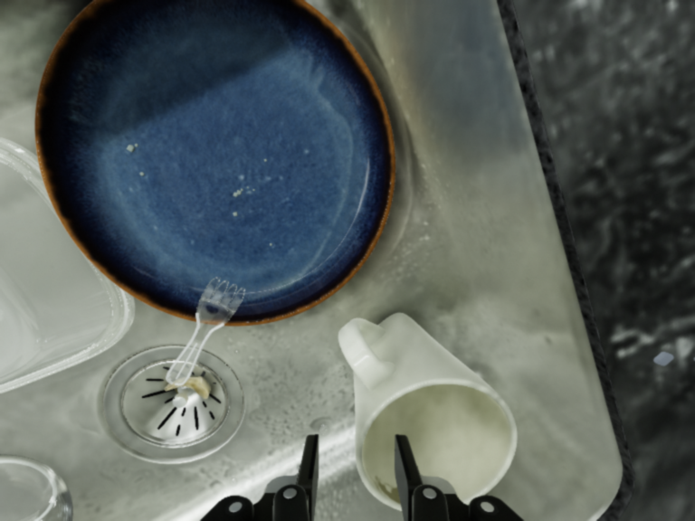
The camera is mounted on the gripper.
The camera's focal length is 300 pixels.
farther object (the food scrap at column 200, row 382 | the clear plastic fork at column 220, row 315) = the food scrap
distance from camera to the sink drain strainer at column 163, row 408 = 28cm
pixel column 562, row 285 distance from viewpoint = 14cm
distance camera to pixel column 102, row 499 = 27cm
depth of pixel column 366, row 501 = 24cm
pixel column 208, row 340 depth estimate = 26cm
